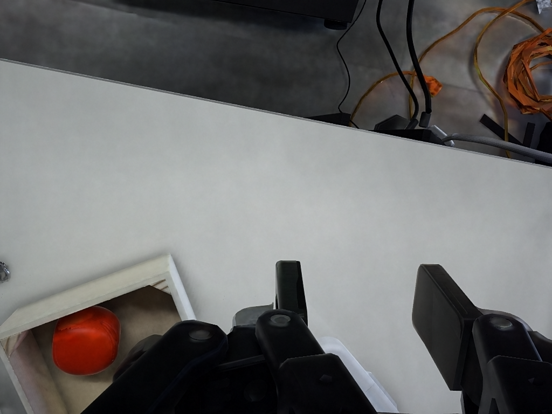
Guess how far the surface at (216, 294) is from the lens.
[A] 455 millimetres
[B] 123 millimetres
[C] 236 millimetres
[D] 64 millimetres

[A] 455 millimetres

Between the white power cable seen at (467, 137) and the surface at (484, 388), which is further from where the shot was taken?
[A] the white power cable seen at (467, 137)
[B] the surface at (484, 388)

[A] the white power cable seen at (467, 137)

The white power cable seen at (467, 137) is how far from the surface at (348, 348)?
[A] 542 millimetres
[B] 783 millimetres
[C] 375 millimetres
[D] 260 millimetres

[C] 375 millimetres

